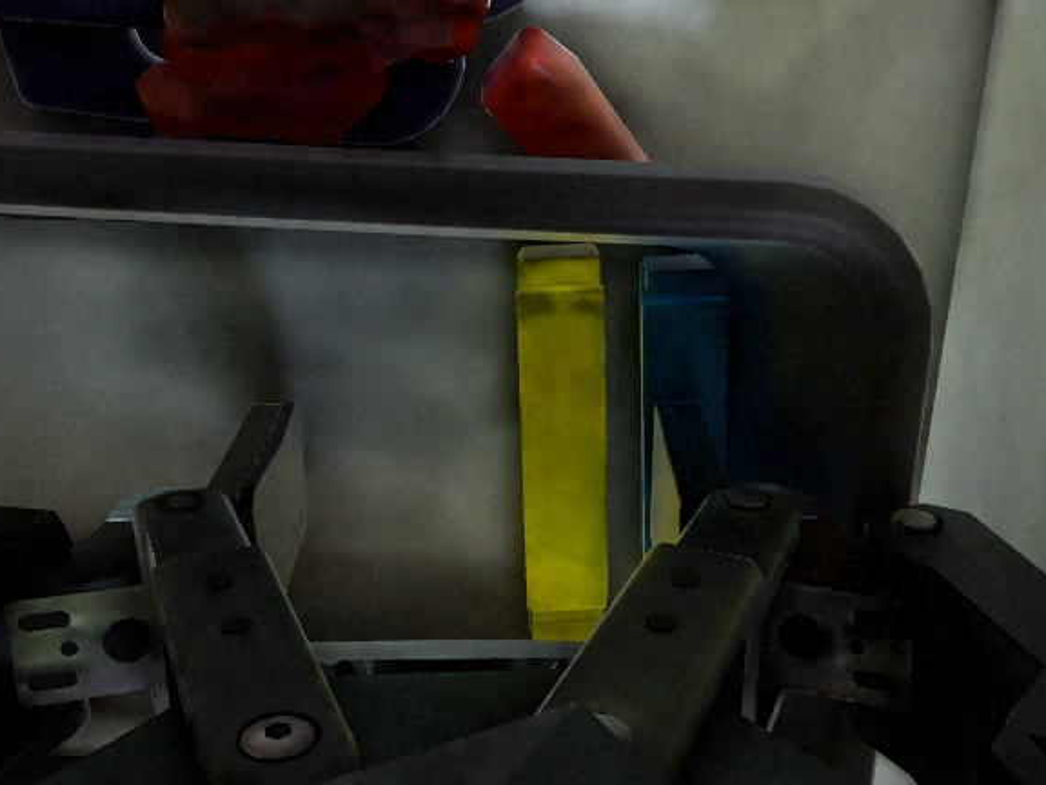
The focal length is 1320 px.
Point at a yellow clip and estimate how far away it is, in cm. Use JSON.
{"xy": [563, 295], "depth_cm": 19.4}
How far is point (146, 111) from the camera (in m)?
0.193
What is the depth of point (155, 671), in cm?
14.9
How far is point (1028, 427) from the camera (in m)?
0.182
